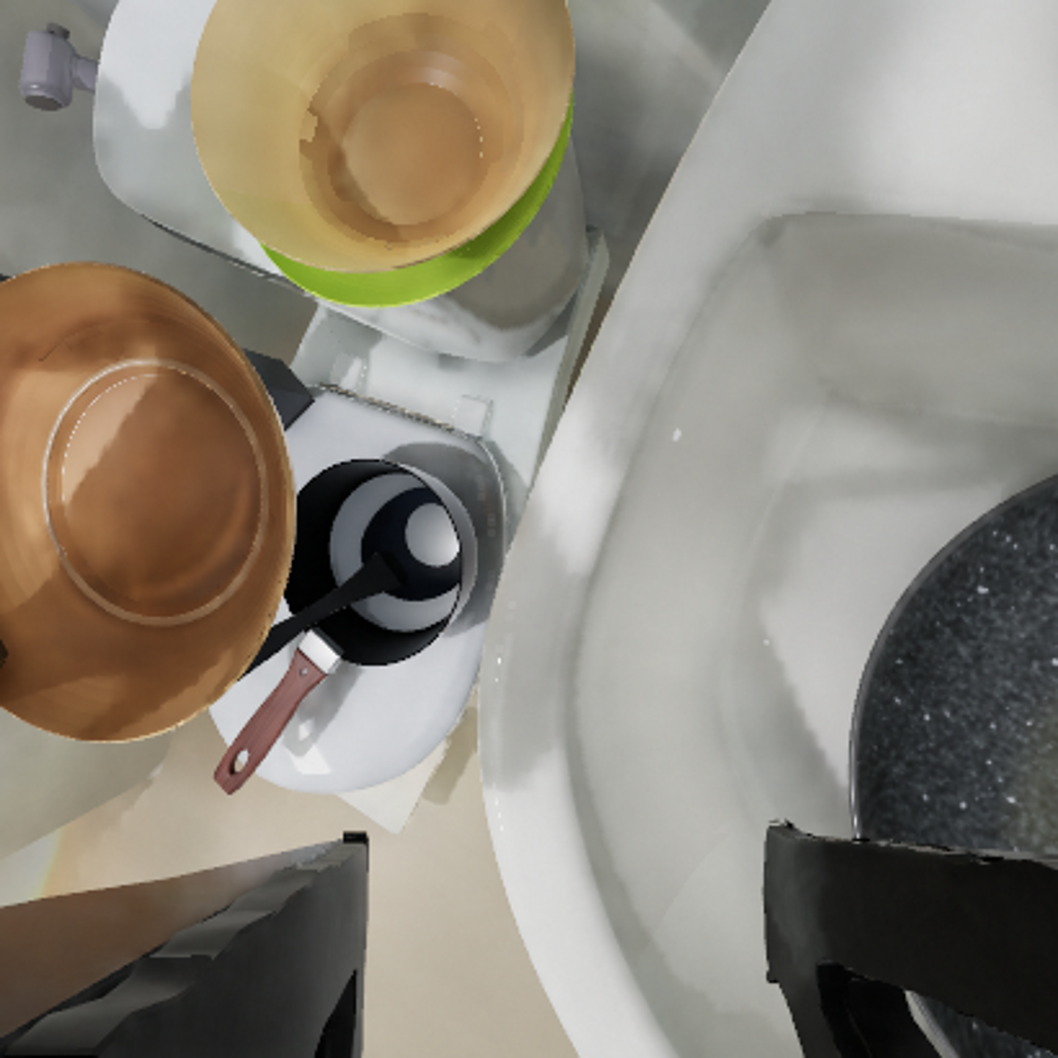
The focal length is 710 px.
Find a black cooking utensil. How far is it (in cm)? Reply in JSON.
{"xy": [380, 576], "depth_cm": 68.4}
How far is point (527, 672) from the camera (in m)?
0.208
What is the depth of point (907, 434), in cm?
28.4
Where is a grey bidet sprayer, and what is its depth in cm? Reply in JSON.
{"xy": [55, 83], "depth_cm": 61.2}
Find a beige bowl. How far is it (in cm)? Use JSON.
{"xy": [398, 52], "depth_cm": 38.0}
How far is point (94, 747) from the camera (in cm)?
107.0
